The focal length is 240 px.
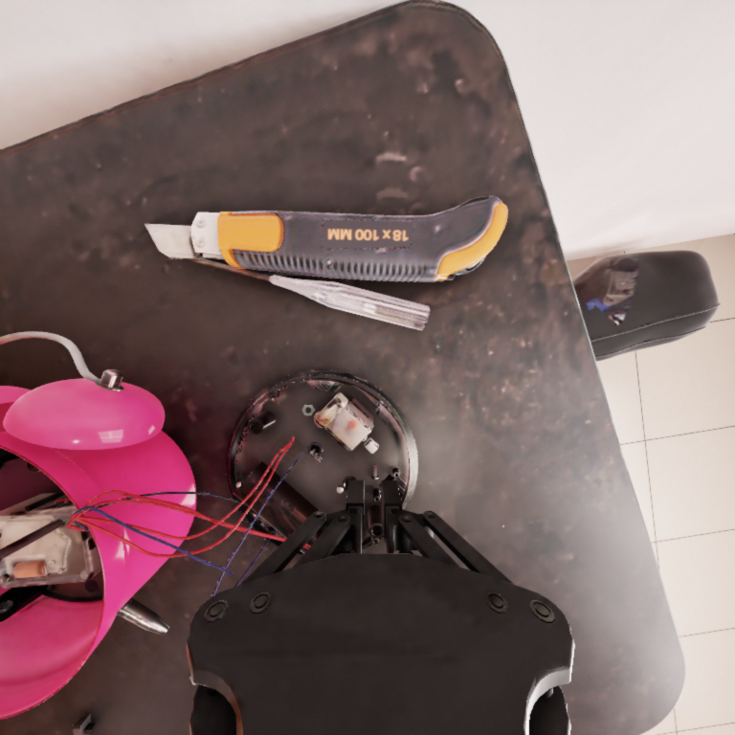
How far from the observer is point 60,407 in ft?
0.310

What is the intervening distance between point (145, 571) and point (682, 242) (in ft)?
5.069

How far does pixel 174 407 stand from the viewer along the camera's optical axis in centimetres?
14.7

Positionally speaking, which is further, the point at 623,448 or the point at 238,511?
the point at 623,448

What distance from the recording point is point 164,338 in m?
0.144

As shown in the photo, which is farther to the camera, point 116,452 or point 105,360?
point 105,360

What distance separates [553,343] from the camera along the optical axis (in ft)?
0.477

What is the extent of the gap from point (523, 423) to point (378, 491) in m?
0.100

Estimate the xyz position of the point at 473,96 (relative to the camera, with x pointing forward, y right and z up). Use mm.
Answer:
(138, 62, 159)

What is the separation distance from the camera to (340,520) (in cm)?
9.3

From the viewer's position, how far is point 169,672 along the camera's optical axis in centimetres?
15.5

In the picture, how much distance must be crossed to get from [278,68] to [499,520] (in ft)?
0.998

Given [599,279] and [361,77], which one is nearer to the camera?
[361,77]

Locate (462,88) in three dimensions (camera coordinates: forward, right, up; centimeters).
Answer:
(13.8, 5.6, 16.3)

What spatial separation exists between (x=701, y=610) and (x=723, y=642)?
16.8 centimetres

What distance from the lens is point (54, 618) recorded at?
0.406ft

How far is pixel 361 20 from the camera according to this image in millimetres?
136
